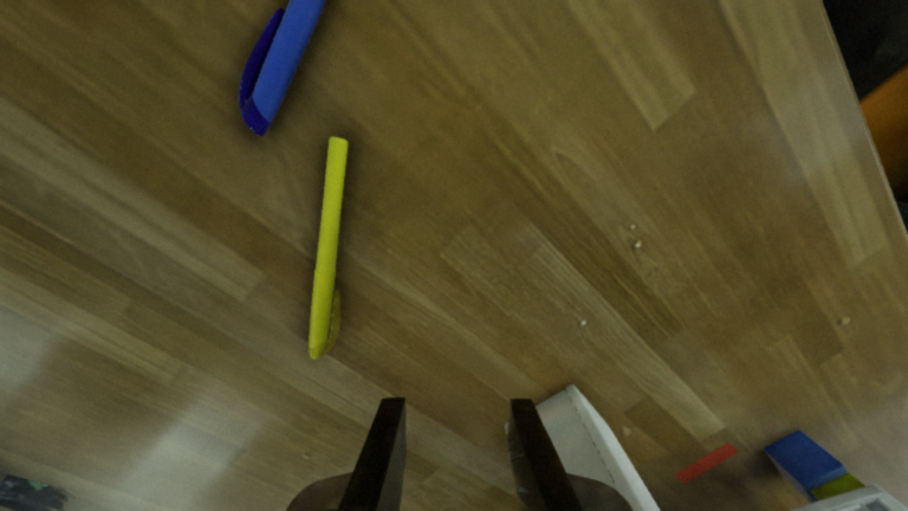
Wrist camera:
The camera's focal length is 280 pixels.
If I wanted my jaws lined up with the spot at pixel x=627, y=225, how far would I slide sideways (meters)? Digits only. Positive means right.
+0.108

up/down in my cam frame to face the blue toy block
down

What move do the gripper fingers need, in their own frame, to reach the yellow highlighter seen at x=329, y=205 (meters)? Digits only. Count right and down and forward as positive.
(-0.067, -0.072, +0.070)

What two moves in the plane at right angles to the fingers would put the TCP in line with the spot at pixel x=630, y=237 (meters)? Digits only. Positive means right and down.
(+0.112, -0.054)

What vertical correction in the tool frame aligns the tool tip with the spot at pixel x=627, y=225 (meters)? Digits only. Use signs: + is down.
-0.061

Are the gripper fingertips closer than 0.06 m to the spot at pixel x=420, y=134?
No

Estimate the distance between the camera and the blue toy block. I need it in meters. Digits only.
0.249

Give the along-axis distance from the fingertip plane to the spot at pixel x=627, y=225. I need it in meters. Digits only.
0.095

